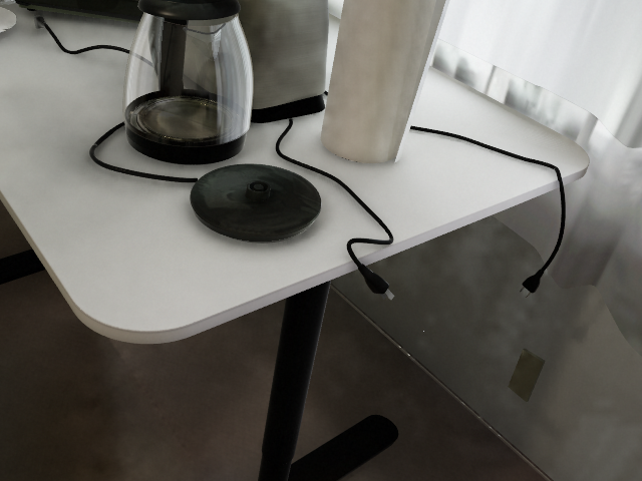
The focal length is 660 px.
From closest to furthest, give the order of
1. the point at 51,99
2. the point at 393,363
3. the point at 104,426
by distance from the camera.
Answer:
the point at 51,99
the point at 104,426
the point at 393,363

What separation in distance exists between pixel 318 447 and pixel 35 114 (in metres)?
0.870

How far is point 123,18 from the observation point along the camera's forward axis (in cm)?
114.7

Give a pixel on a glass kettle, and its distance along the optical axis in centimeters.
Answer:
(211, 70), 74.7 centimeters

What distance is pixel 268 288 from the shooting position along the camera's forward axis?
64.4 cm

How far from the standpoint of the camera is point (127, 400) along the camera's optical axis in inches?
55.84

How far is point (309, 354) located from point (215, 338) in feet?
2.204

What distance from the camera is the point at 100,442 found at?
1325mm

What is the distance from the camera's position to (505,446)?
148.1 cm

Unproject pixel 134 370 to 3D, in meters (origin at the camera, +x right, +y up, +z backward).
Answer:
(-0.423, -0.295, -1.488)

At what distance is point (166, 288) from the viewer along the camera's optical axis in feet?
2.038

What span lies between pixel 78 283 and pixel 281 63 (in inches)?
17.13

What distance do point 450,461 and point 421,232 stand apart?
83.4cm

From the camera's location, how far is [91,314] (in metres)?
0.579

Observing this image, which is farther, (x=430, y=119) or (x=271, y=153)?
(x=430, y=119)

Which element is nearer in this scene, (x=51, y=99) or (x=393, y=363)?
(x=51, y=99)

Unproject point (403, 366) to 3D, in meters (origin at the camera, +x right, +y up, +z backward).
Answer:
(0.203, -0.310, -1.631)

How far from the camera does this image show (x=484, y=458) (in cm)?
144.6
